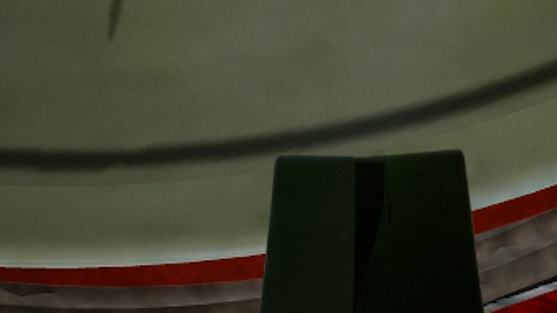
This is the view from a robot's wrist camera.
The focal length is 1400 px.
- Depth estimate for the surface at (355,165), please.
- Close to 8.0cm.
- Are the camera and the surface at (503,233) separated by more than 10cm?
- yes
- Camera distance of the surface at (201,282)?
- 22.6cm from the camera.
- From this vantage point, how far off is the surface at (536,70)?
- Looks like 15.7cm.
